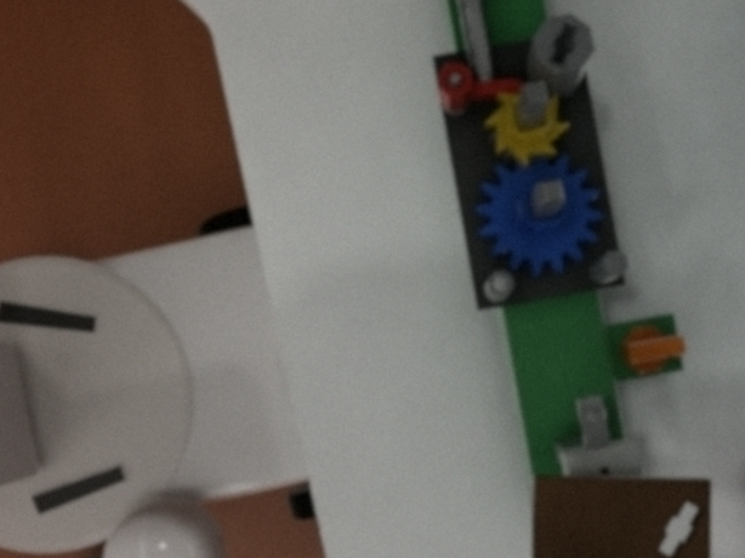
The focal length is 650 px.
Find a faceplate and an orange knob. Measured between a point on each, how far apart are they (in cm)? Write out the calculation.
Faceplate: pixel (597, 522), depth ≈ 18.7 cm
Orange knob: pixel (644, 351), depth ≈ 24.5 cm
Gap in the image plane ≈ 5.7 cm
Depth gap = 24.5 − 18.7 = 5.8 cm
Total distance = √(gap in the image plane² + depth gap²) = √(5.7² + 5.8²) = 8.1 cm
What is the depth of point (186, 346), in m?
0.72
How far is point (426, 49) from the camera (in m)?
0.30
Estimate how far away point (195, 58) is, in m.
1.05
